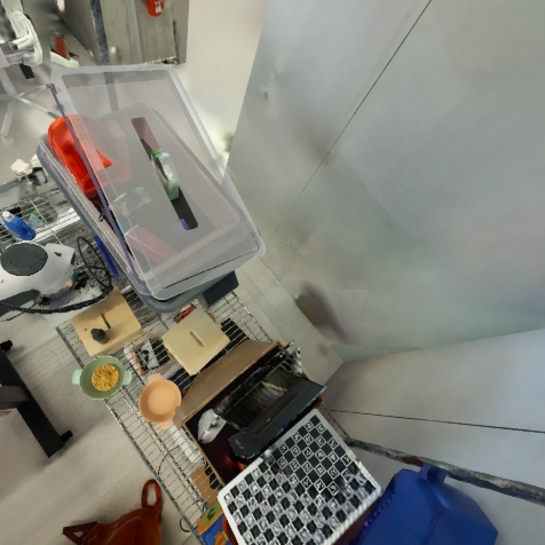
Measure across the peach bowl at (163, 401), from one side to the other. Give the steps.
Physical size ≈ 11.3 cm
Edges: (141, 392), (174, 408)
Size in the image = √((174 - 141)² + (408 - 392)²) = 37 px
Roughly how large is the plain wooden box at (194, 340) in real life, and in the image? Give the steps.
Physical size ≈ 14.8 cm
Edges: (179, 322), (211, 359)
Size in the image = √((211 - 179)² + (359 - 322)²) = 49 px
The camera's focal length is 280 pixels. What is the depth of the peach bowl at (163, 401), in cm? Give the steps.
Depth = focal length · physical size / size in the image = 280 · 11.3 / 37 = 85.5 cm
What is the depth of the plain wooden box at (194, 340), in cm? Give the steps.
Depth = focal length · physical size / size in the image = 280 · 14.8 / 49 = 84.6 cm
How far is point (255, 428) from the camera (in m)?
0.642
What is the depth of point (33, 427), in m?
1.263
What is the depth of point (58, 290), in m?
0.635
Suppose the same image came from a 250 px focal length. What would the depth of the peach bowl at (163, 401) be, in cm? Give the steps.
Depth = focal length · physical size / size in the image = 250 · 11.3 / 37 = 76.4 cm
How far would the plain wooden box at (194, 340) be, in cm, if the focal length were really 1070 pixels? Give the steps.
Depth = focal length · physical size / size in the image = 1070 · 14.8 / 49 = 323.2 cm
